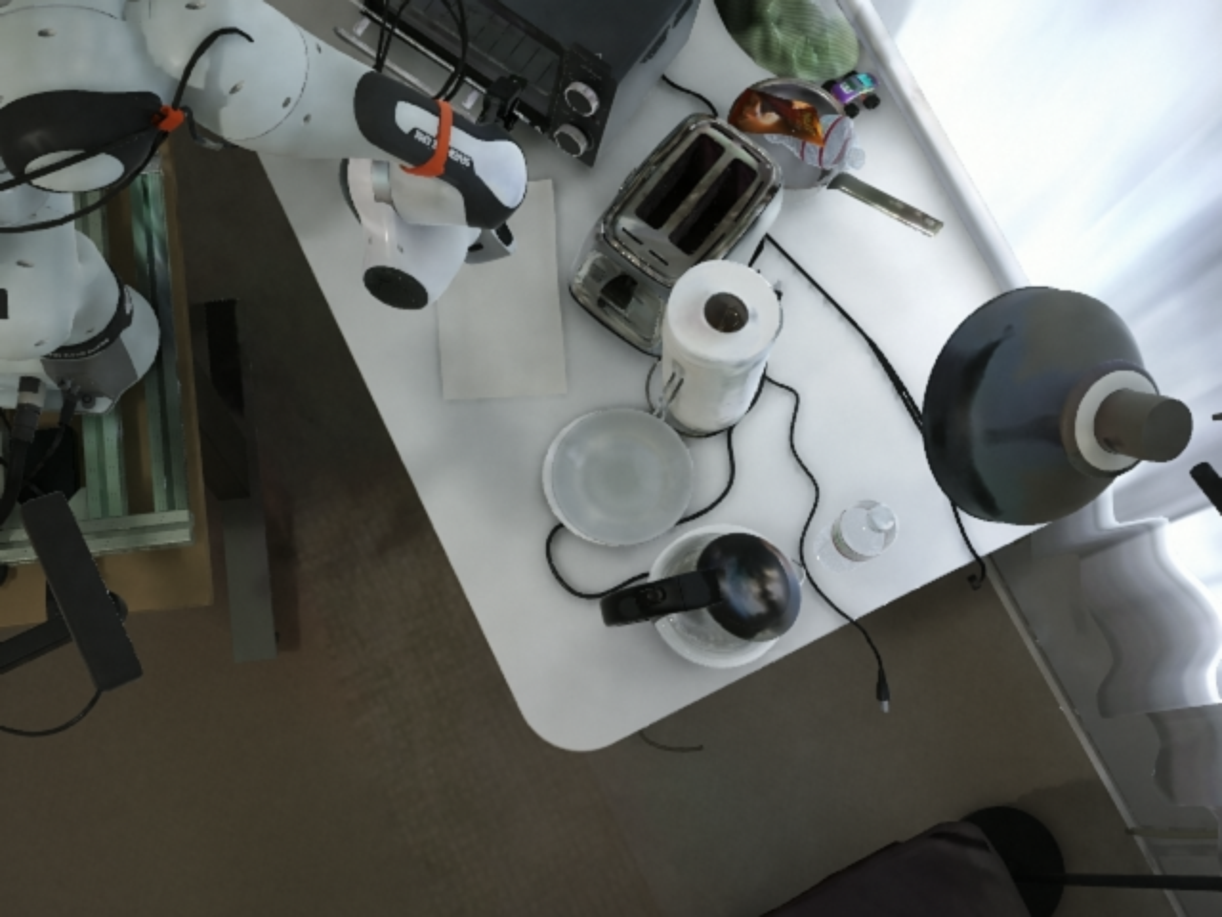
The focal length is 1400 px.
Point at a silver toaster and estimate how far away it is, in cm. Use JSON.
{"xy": [676, 218], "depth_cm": 159.9}
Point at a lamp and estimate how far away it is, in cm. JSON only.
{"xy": [1016, 419], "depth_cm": 111.9}
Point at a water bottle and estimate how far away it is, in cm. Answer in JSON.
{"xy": [854, 549], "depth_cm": 156.1}
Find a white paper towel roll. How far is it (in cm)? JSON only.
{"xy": [732, 363], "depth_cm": 145.8}
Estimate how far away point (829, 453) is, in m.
1.74
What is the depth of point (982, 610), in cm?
247.8
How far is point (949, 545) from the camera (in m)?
1.72
